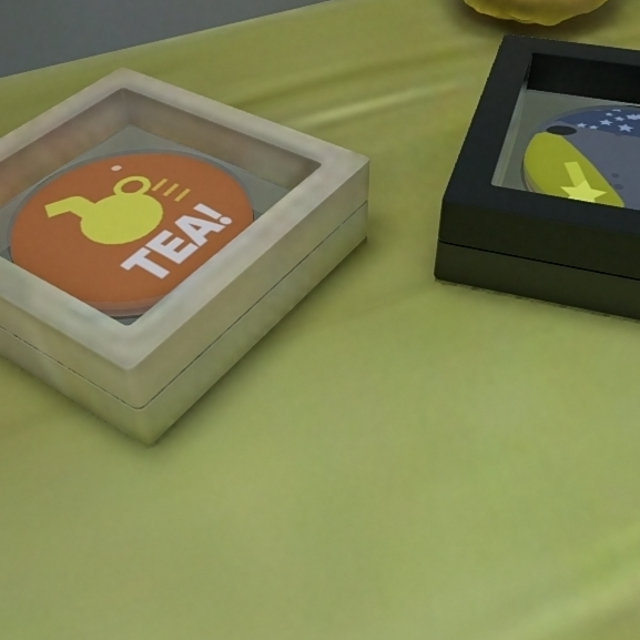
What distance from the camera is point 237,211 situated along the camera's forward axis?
163 mm

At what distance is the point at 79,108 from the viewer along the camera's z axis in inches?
7.00

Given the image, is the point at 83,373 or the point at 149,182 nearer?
the point at 83,373

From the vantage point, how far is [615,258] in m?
0.15

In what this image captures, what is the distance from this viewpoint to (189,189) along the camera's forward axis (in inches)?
6.60

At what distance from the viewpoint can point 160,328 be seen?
0.429 ft

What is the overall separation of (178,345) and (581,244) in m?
0.07

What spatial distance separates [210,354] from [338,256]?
0.04 m

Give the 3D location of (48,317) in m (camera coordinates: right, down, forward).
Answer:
(-0.043, 0.000, 0.133)

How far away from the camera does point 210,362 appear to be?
0.14 metres

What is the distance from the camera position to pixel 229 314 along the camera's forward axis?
0.14 metres

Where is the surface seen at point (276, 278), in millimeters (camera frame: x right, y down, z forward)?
(-8, -7, 151)

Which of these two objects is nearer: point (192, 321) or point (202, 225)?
point (192, 321)

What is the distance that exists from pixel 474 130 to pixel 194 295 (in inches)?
2.73

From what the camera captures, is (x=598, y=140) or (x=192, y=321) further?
(x=598, y=140)

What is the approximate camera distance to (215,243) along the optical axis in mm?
156

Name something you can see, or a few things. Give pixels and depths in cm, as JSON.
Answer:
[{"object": "small wooden picture box", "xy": [138, 222], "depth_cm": 16.0}]

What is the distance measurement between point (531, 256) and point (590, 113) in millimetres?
50
